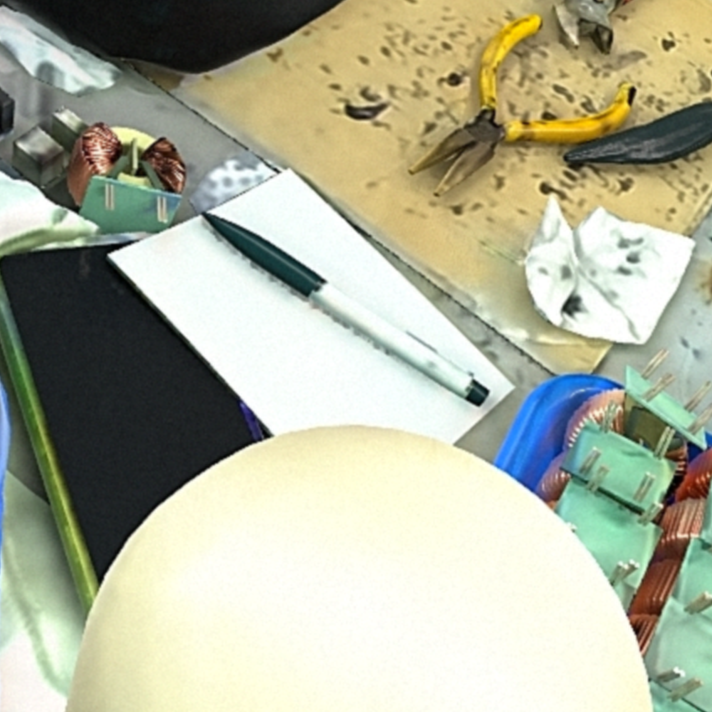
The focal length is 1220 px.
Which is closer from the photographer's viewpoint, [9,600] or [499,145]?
[9,600]

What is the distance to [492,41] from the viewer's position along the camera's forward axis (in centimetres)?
55.9

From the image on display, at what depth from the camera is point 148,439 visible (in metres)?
0.407

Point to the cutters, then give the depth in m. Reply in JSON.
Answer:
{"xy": [583, 9], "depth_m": 0.587}

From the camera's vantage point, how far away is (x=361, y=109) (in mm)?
528

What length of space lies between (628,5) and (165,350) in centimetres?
32.3

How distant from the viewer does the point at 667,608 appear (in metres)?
0.391

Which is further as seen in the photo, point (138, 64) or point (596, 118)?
point (596, 118)

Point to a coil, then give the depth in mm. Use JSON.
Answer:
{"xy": [130, 167], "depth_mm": 453}

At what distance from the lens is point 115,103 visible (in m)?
0.497

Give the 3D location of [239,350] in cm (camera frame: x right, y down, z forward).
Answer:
(-4.2, -0.2, 43.8)

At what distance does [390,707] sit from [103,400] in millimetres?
287

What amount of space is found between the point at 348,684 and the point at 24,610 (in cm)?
25.8

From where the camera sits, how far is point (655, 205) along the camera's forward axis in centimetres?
54.5

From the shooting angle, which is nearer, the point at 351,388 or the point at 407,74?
the point at 351,388

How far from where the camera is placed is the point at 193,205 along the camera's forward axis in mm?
478

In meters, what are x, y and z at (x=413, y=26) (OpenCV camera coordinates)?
(0.027, -0.153, 0.564)

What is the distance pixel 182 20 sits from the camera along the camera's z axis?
48.2 cm
